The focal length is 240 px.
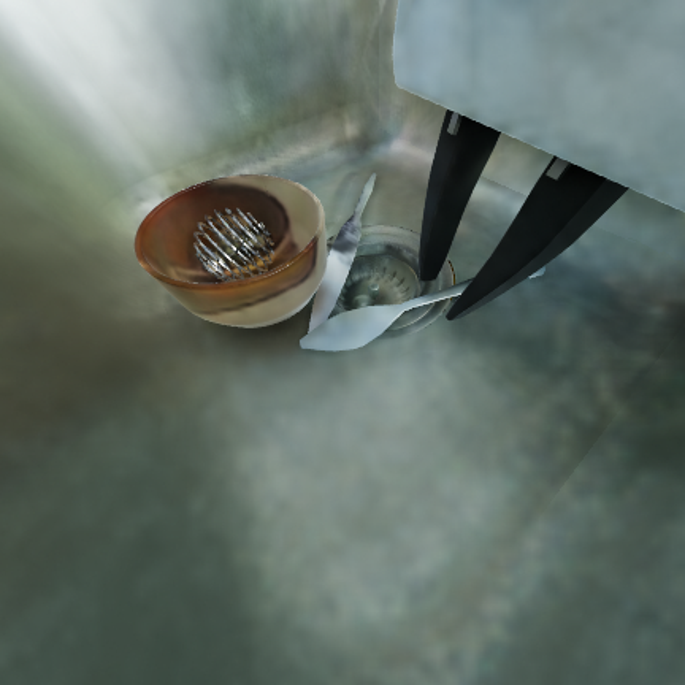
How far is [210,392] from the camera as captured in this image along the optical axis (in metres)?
0.15

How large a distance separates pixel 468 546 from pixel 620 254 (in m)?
0.23

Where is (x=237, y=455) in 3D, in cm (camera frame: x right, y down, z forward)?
(-5.3, 5.5, 13.3)

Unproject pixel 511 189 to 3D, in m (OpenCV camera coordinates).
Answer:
(0.159, -0.146, 0.198)

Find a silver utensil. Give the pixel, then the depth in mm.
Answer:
(332, 276), 194 mm

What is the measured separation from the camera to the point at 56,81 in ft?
0.50

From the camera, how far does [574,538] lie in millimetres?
91

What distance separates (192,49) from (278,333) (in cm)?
22.9

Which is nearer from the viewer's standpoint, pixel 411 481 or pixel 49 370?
pixel 49 370

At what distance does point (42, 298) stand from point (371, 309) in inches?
6.46

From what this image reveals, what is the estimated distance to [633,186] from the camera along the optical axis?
0.06 metres

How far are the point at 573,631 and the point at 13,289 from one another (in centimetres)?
22.7

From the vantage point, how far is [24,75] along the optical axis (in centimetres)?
14.5

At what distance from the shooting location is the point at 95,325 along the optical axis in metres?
0.13

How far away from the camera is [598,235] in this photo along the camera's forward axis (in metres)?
0.17

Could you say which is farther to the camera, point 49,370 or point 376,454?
point 376,454

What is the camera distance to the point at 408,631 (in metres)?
0.10

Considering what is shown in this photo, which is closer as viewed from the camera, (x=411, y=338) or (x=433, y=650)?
(x=433, y=650)
